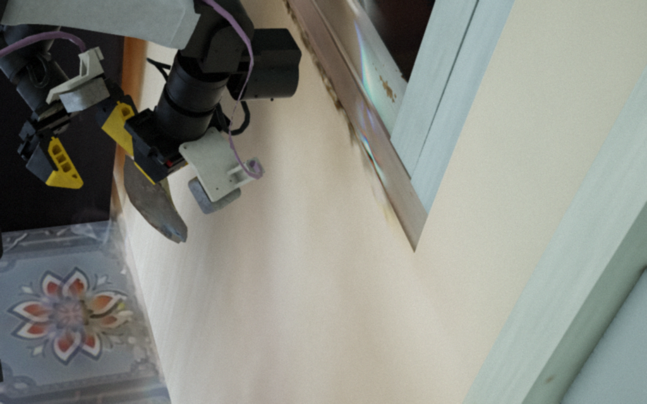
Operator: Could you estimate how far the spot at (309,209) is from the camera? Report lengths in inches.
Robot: roughly 50.6 in
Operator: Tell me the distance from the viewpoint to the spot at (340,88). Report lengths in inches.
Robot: roughly 46.4 in
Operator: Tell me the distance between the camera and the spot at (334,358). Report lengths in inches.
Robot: roughly 49.4 in
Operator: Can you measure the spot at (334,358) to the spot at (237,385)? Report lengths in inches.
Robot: roughly 16.6 in
